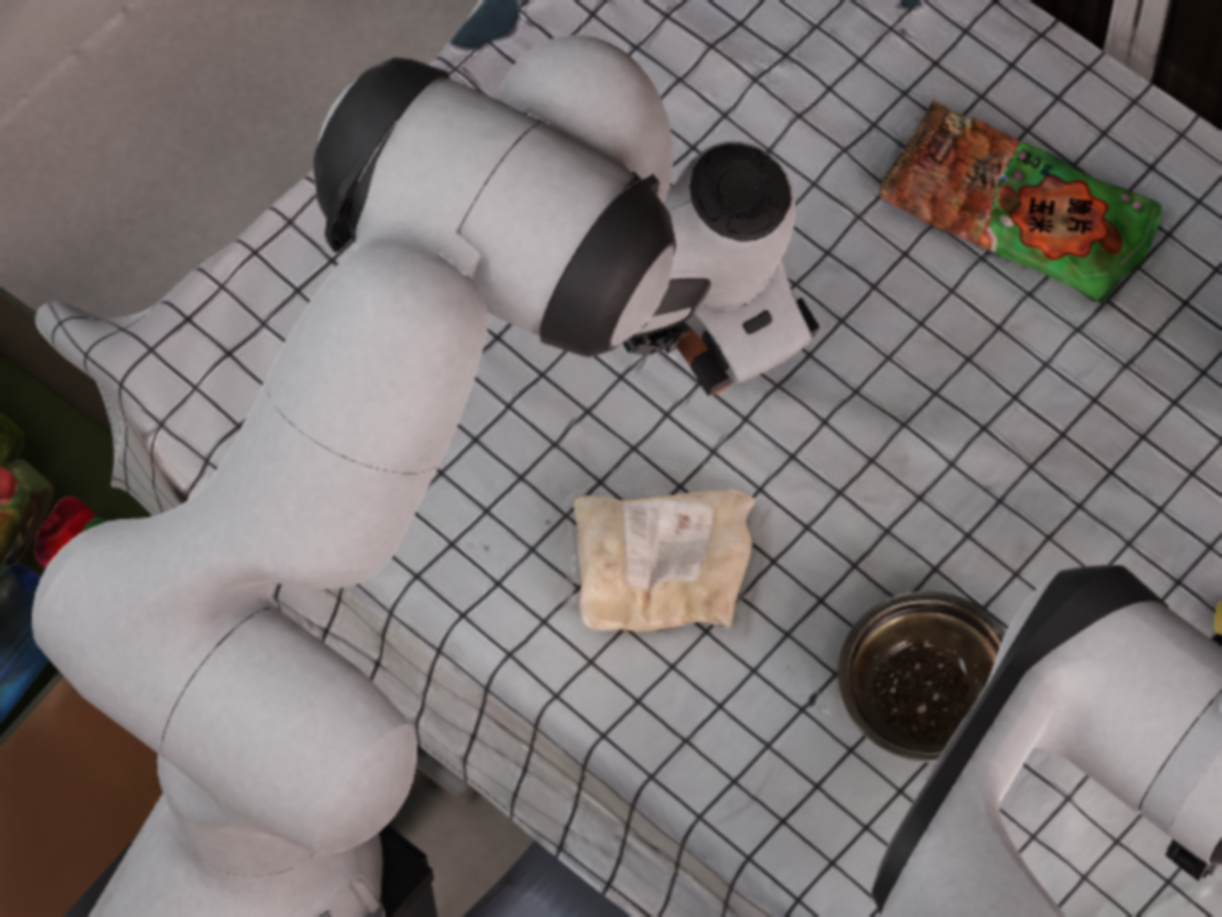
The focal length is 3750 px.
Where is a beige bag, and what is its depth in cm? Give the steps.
Pixel: (677, 578)
Opposite edges: (579, 564), (749, 558)
Apparent span = √((749 − 579)² + (564 − 558)²) = 170 px
Physical span ≈ 12.7 cm
Distance from the camera = focal length × physical span / apparent span = 3750 × 12.7 / 170 = 280.1 cm
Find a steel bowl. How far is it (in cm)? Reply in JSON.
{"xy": [871, 643], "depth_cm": 277.0}
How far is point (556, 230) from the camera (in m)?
2.101
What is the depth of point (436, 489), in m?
2.856
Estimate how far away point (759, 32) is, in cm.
302.2
